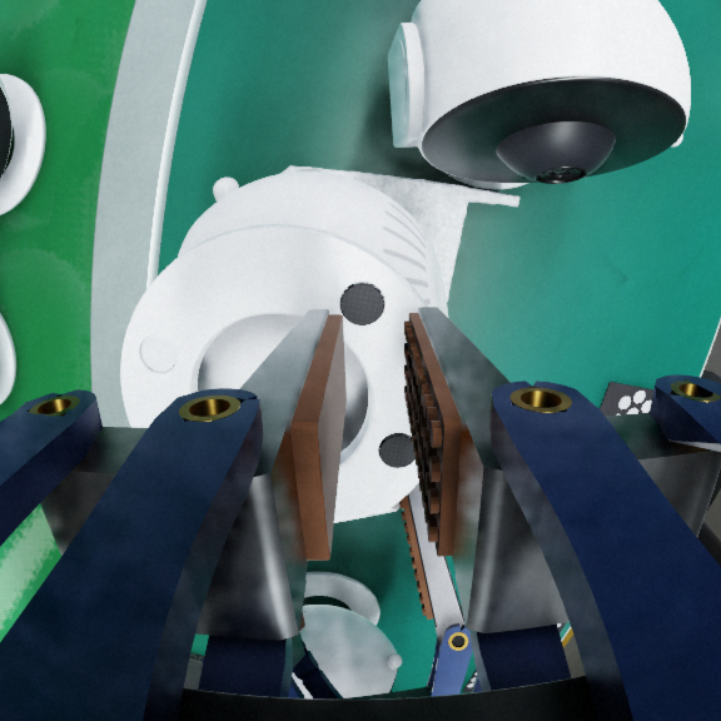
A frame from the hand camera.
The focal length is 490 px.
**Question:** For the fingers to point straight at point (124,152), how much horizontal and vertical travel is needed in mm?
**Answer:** The in-plane displacement between the gripper axis and point (124,152) amounts to 130 mm to the left and 68 mm up.

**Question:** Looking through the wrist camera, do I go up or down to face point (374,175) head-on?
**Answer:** In the camera picture, the vertical way to aim at point (374,175) is up.

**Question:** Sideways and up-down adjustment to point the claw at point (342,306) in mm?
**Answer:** The end effector points straight at point (342,306) after shifting 7 mm to the left and 10 mm up.

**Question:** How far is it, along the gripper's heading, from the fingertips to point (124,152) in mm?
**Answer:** The forward distance from the fingertips along the gripper's axis to point (124,152) is 145 mm.

